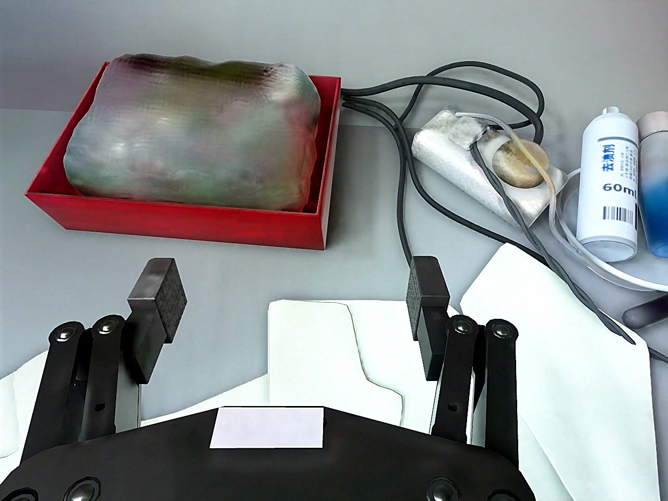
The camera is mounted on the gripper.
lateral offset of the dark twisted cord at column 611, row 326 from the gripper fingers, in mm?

right: 209 mm

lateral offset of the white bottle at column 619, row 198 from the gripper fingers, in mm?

right: 220 mm

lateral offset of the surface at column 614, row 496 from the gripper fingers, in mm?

right: 180 mm

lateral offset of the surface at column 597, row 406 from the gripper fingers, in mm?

right: 183 mm

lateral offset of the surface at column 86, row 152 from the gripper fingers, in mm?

left: 158 mm

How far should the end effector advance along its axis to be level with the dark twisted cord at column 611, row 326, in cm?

11.1 cm

